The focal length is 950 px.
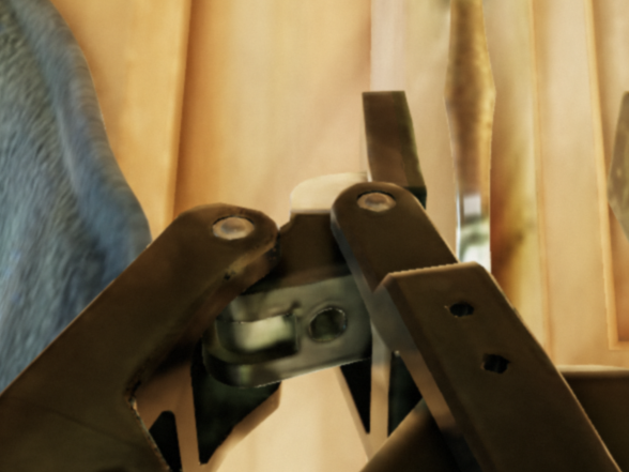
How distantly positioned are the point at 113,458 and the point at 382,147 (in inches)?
2.87

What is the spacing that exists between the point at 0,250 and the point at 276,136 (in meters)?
0.078

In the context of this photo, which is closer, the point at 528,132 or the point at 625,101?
the point at 625,101

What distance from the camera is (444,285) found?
0.323 feet

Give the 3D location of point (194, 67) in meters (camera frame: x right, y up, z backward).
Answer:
(-0.033, 0.046, -0.261)

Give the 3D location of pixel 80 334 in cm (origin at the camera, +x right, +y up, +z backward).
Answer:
(-2.4, -1.0, -9.9)

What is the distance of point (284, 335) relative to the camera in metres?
0.123

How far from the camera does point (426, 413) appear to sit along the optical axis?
0.308 ft

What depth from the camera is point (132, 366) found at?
0.095 meters

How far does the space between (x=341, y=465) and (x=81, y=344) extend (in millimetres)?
134

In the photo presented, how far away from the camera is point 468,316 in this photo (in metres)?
0.094

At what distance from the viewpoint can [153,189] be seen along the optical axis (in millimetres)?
234

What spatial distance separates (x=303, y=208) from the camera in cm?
13.1

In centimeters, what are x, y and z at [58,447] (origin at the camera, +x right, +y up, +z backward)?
(-2.3, -1.9, -8.5)

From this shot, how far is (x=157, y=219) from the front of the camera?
232 mm

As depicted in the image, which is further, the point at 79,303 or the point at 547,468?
the point at 79,303

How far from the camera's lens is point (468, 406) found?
8.3 centimetres

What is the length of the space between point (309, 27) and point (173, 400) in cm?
17.6

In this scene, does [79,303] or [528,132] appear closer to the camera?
[79,303]

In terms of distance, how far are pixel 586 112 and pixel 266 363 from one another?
130 millimetres

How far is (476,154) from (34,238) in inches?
3.56

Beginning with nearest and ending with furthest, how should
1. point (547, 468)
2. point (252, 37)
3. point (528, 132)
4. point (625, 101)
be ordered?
1. point (547, 468)
2. point (625, 101)
3. point (528, 132)
4. point (252, 37)

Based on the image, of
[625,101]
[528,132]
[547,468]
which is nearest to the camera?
[547,468]
